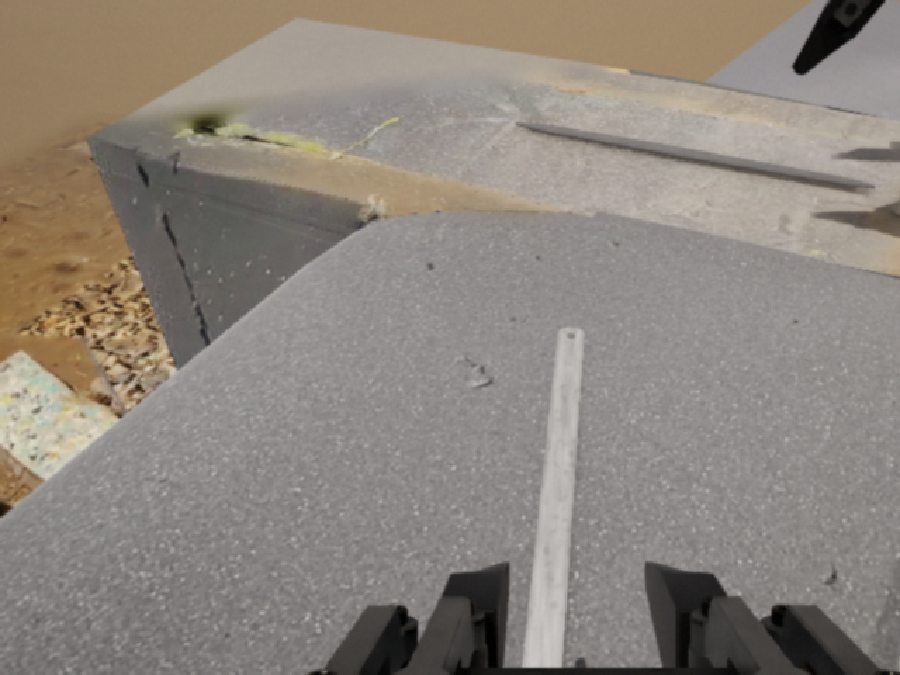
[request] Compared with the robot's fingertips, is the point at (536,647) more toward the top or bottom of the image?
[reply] bottom
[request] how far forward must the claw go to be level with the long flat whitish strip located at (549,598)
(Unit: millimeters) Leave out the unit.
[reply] 68
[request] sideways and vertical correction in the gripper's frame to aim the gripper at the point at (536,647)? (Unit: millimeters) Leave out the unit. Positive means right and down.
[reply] (-12, 44)
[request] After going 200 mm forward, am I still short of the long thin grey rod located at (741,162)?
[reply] yes
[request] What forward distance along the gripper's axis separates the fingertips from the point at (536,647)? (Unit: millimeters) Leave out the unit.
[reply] 52
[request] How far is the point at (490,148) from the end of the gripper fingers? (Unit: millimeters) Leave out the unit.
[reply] 405
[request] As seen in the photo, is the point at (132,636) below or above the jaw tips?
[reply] below
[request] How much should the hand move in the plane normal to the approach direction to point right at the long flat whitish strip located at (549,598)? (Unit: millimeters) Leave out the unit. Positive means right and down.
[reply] (-8, 32)
